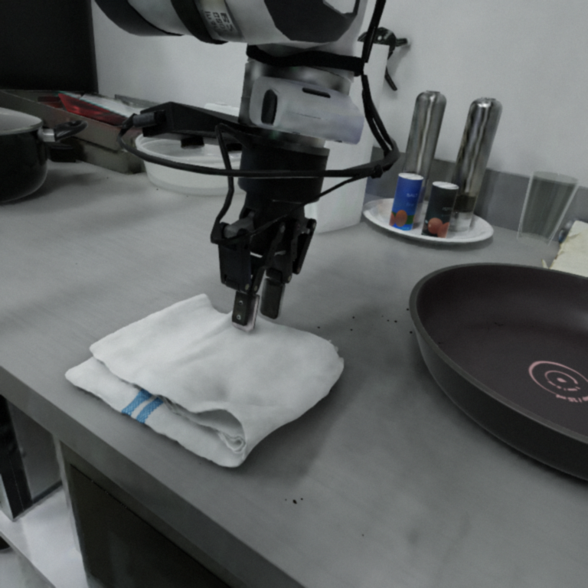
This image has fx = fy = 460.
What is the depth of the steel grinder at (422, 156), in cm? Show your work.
Real span: about 5.0 cm
Edge pixels: (405, 152), (433, 159)
Span in the image = sqrt((433 - 405)^2 + (159 - 152)^2) = 29 px
Distance from the camera = focal length * real span / span in the image = 460 * 5.0 / 29 = 79.3 cm
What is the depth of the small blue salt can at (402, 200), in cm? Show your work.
Real span: about 4.0 cm
Edge pixels: (393, 199), (417, 203)
Span in the image = sqrt((417 - 393)^2 + (203 - 199)^2) = 24 px
Distance from the camera = focal length * real span / span in the image = 460 * 4.0 / 24 = 76.7 cm
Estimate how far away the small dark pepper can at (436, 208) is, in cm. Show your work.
Real span: about 4.1 cm
Edge pixels: (427, 206), (452, 213)
Span in the image = sqrt((452 - 427)^2 + (213 - 206)^2) = 26 px
Distance from the camera = focal length * real span / span in the image = 460 * 4.1 / 26 = 72.5 cm
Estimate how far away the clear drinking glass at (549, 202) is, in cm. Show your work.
Real span: about 13.1 cm
Edge pixels: (538, 247), (557, 173)
Span in the image = sqrt((557 - 538)^2 + (247 - 173)^2) = 76 px
Distance from the camera = focal length * real span / span in the image = 460 * 13.1 / 76 = 79.3 cm
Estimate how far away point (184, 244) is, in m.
0.66
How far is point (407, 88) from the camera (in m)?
0.90
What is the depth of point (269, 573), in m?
0.27
